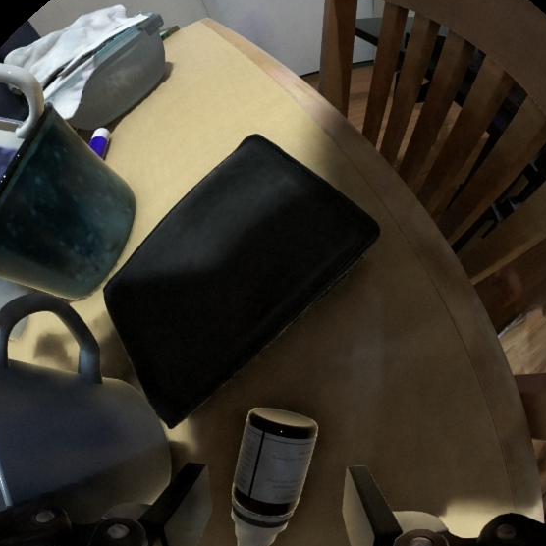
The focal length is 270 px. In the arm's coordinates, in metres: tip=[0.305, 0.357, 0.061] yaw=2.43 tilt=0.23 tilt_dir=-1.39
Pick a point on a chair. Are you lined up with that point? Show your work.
Chair: at (527, 224)
Where the gripper would land: (287, 467)
Offset right in the image: about 0.138 m
Offset up in the image: about 0.112 m
Image right, in the arm's axes = (cos(yaw), sin(yaw)) = (cos(2.43), sin(2.43)) = (-0.757, 0.653)
Image up, in the arm's axes = (-sin(yaw), cos(yaw)) = (-0.653, -0.757)
Move = offset right * image right + offset up * image up = 0.138 * (-0.757, 0.653) + 0.112 * (-0.653, -0.757) = (-0.178, 0.005) m
New position = tip + move = (0.305, 0.357) + (-0.178, 0.005) = (0.127, 0.362) m
Length of the move = sqrt((-0.178)^2 + 0.005^2) = 0.178 m
Lined up (within 0.02 m)? 0.178 >= 0.02, so no
